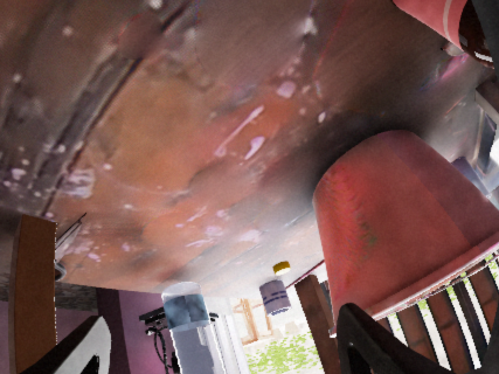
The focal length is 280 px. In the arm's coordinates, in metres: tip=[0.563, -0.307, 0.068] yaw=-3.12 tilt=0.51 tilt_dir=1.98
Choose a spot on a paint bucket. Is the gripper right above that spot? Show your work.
Paint bucket: pixel (407, 224)
Where the gripper would land: (167, 99)
Gap right in the image: about 0.159 m
Gap up in the image: about -0.061 m
Image right, in the arm's axes = (cos(yaw), sin(yaw)) = (cos(-3.12), sin(-3.12)) = (-1.000, -0.022)
Image up, in the arm's axes = (-sin(yaw), cos(yaw)) = (0.022, -1.000)
Move = gap right * image right + gap up * image up = 0.159 * (-1.000, -0.022) + (-0.061) * (0.022, -1.000) = (-0.160, 0.058) m
New position = tip + move = (0.563, -0.307) + (-0.160, 0.058) = (0.403, -0.249) m
Length of the move = sqrt((-0.160)^2 + 0.058^2) = 0.170 m
Lined up (within 0.02 m)? 0.170 >= 0.02, so no
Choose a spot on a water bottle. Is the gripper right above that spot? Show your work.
Water bottle: pixel (203, 367)
Where the gripper would land: (167, 99)
Gap right in the image: about -0.029 m, ignoring height (the point only appears right of the landing spot because of the viewpoint)
Gap up in the image: about -0.282 m
Image right, in the arm's axes = (cos(yaw), sin(yaw)) = (cos(-3.12), sin(-3.12)) = (-1.000, -0.022)
Image up, in the arm's axes = (-sin(yaw), cos(yaw)) = (0.022, -1.000)
Move = gap right * image right + gap up * image up = -0.029 * (-1.000, -0.022) + (-0.282) * (0.022, -1.000) = (0.023, 0.283) m
New position = tip + move = (0.563, -0.307) + (0.023, 0.283) = (0.586, -0.024) m
Length of the move = sqrt(0.023^2 + 0.283^2) = 0.284 m
Lined up (within 0.02 m)? 0.284 >= 0.02, so no
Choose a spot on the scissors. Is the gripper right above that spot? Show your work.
Scissors: pixel (73, 231)
Where the gripper would land: (167, 99)
Gap right in the image: about -0.121 m
Gap up in the image: about -0.117 m
Image right, in the arm's axes = (cos(yaw), sin(yaw)) = (cos(-3.12), sin(-3.12)) = (-1.000, -0.022)
Image up, in the arm's axes = (-sin(yaw), cos(yaw)) = (0.022, -1.000)
Move = gap right * image right + gap up * image up = -0.121 * (-1.000, -0.022) + (-0.117) * (0.022, -1.000) = (0.118, 0.120) m
New position = tip + move = (0.563, -0.307) + (0.118, 0.120) = (0.681, -0.187) m
Length of the move = sqrt(0.118^2 + 0.120^2) = 0.168 m
Lined up (within 0.02 m)? 0.168 >= 0.02, so no
